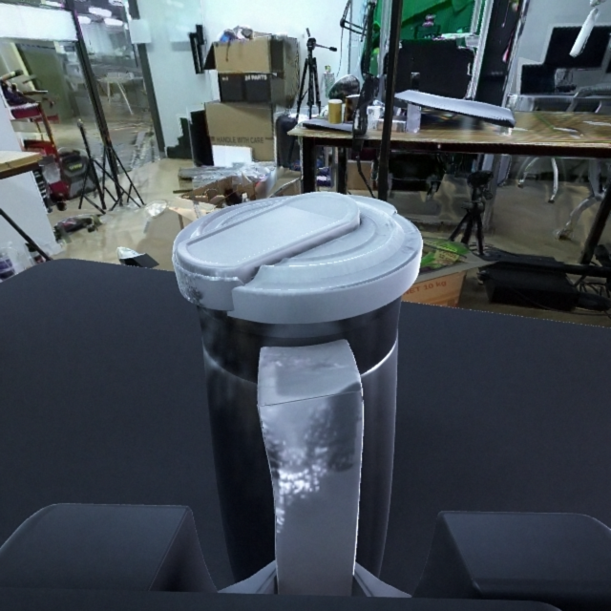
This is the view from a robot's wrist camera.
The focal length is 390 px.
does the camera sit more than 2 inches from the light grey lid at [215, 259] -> Yes.
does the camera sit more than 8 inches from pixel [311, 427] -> No.
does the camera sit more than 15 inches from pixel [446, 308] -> Yes.
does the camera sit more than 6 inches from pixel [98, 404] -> Yes.
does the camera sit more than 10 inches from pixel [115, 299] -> Yes.
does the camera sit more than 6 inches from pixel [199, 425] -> Yes.
